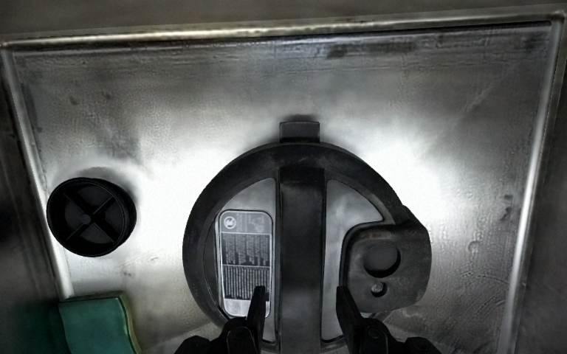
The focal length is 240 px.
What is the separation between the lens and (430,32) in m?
0.22

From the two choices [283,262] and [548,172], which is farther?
[548,172]

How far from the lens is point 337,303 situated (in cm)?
15.9

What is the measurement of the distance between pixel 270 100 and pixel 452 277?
28.0 centimetres

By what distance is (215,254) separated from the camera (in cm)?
21.6

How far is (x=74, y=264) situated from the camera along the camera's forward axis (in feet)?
0.89

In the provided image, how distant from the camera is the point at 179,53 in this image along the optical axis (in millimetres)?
225

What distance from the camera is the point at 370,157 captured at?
24.8 centimetres

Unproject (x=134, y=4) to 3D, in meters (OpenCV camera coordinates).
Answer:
(-0.111, -0.129, 0.180)

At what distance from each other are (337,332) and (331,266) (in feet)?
0.25

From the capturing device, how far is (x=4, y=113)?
0.23m

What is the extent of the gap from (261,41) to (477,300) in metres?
0.36

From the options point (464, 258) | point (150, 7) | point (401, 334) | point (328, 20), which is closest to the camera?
point (150, 7)

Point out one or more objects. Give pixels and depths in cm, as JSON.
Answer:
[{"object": "black sink drain stopper", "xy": [91, 228], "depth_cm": 25.6}]

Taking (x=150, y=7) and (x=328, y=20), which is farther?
(x=328, y=20)

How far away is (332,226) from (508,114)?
8.07 inches

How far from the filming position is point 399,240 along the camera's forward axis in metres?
0.20

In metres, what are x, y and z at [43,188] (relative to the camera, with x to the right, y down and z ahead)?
(-0.251, 0.012, 0.253)
